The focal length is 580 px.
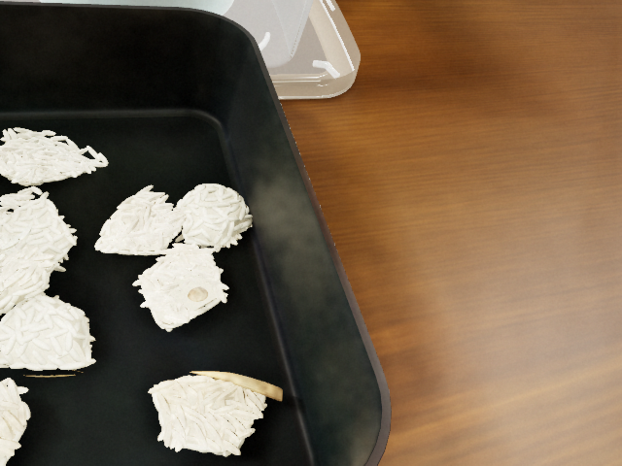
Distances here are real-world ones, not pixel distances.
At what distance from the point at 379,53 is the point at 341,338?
0.211 meters

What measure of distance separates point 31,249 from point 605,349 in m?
0.191

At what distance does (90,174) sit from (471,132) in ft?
0.567

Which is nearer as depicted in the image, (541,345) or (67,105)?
(541,345)

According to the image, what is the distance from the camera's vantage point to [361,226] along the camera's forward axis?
0.223 meters

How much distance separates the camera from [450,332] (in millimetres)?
197

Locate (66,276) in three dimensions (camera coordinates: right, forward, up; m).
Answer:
(-0.076, 0.181, -0.013)

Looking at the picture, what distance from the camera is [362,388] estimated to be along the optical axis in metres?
0.133

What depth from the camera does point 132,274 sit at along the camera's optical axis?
0.609 ft

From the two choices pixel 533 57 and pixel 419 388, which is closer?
pixel 419 388

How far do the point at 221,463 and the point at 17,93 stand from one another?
0.159 meters

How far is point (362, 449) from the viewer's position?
0.125 meters

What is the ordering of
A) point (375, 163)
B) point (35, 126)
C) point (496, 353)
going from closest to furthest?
1. point (496, 353)
2. point (35, 126)
3. point (375, 163)

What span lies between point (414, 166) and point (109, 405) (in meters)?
0.158

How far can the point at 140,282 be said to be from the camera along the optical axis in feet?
0.567

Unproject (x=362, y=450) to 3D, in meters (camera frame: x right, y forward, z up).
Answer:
(0.011, 0.124, -0.047)

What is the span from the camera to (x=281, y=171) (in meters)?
0.182

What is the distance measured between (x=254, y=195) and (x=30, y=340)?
86mm

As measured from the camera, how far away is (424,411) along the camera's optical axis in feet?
0.576

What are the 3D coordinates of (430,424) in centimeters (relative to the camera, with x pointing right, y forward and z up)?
(3.5, 17.3, -5.7)

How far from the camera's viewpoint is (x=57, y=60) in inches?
8.54

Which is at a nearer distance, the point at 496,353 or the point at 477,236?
the point at 496,353

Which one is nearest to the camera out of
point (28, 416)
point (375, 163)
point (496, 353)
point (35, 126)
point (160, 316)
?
point (28, 416)
